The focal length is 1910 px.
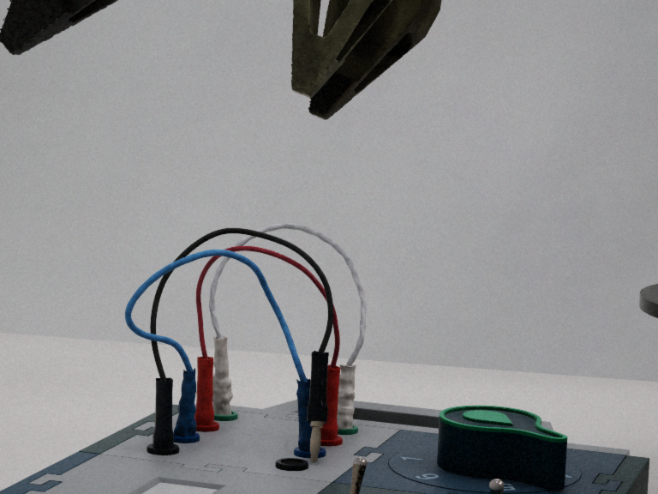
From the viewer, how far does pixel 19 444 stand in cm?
112.0

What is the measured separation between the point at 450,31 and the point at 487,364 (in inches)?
9.64

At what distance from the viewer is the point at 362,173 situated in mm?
1411

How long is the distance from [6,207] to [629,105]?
1.561 feet

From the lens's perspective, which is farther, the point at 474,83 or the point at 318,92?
the point at 474,83

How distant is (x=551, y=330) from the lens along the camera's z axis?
1392mm

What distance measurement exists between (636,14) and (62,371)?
481 millimetres

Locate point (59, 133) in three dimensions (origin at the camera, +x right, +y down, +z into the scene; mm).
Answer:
(-205, -86, 1450)

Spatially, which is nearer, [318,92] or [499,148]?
[318,92]

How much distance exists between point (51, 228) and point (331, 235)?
21.6cm

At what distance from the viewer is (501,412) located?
796 mm

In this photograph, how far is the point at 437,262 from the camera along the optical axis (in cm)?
140.4

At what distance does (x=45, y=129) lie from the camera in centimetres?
145.2

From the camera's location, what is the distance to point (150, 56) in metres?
1.435

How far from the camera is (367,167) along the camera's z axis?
55.52 inches

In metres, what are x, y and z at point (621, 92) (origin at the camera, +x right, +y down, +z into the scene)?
(0.211, -0.111, 1.375)
